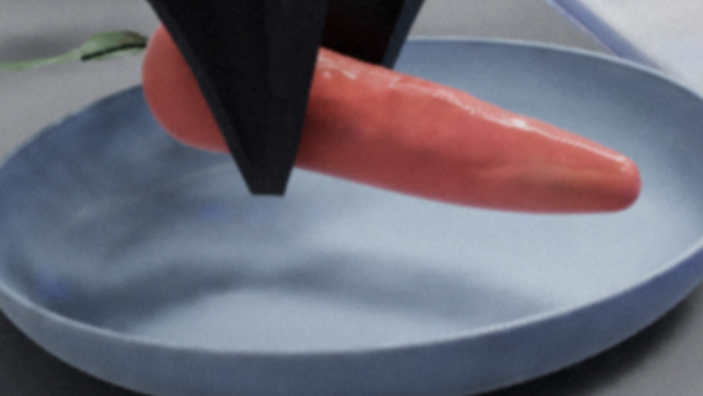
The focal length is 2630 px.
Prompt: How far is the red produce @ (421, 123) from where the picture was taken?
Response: I'd say 0.631 meters.

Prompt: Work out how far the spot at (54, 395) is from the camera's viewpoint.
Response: Estimated at 0.628 meters.

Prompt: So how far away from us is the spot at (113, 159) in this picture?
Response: The camera is 0.723 meters from the spot at (113, 159).

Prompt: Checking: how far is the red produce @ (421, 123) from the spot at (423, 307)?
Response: It's about 0.046 meters.

